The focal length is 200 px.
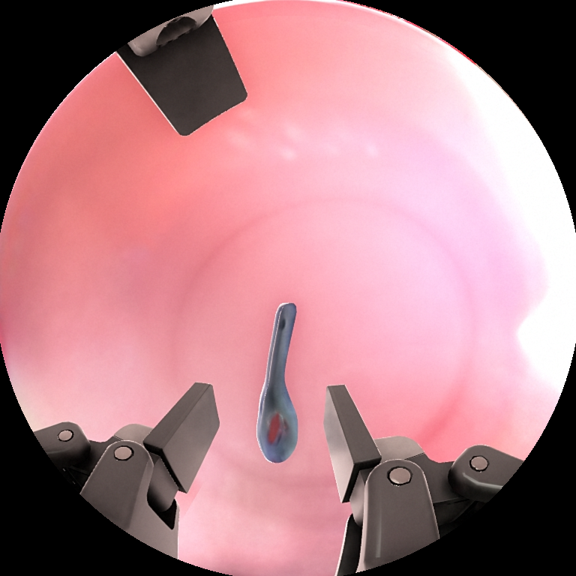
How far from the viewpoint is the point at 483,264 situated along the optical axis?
0.311ft

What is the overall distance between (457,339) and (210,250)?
0.196 metres

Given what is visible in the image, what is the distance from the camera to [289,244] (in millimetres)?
119

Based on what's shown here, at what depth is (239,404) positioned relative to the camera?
0.123 metres

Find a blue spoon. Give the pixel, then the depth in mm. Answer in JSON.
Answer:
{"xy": [277, 445], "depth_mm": 112}

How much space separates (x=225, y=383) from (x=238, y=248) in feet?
0.295

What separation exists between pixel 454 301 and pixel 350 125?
14.2 cm

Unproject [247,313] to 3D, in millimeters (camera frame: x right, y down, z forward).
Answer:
(-24, 16, 120)

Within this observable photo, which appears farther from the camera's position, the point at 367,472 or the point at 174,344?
the point at 174,344

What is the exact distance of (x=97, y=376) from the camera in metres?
0.062

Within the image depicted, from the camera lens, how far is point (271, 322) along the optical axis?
12.1 centimetres

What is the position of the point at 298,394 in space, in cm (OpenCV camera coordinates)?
(0.7, 7.1, 12.2)

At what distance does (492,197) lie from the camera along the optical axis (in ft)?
0.208

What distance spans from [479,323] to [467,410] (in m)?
0.079

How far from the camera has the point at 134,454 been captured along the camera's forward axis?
0.92 inches

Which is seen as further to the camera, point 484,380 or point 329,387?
point 484,380

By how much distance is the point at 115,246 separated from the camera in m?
0.060

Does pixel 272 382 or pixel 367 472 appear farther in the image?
pixel 272 382
